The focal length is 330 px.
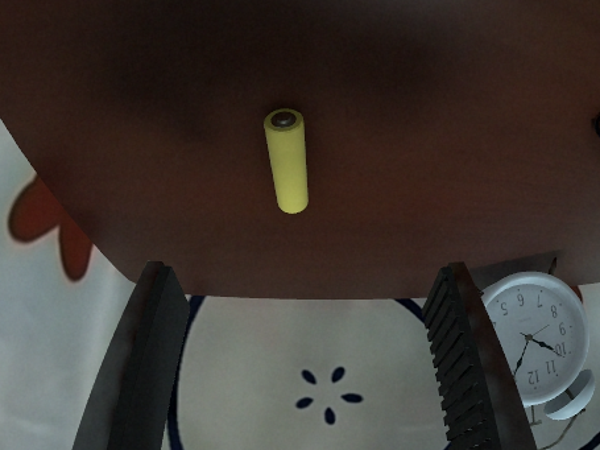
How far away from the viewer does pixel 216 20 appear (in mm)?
87

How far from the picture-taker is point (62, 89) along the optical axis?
102 millimetres

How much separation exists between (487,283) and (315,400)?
0.591 ft

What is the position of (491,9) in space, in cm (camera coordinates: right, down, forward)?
(6.0, -6.8, 7.7)

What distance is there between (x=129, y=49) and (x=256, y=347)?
236 millimetres

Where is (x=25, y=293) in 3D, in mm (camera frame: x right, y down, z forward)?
(-158, 40, 144)

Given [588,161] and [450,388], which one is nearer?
[450,388]

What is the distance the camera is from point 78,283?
19.5 centimetres

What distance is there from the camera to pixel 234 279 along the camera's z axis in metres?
0.250

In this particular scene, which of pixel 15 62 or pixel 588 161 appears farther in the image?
pixel 588 161

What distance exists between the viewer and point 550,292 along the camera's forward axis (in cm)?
20.9

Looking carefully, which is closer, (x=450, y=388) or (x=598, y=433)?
(x=450, y=388)

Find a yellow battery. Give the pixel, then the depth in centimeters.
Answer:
[280, 129], 11.0 centimeters

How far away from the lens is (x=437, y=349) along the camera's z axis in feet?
0.261

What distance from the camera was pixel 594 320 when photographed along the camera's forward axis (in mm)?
270

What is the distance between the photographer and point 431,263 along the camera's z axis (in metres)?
0.226

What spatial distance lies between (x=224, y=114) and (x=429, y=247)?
0.502ft

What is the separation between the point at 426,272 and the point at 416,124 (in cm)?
14.9
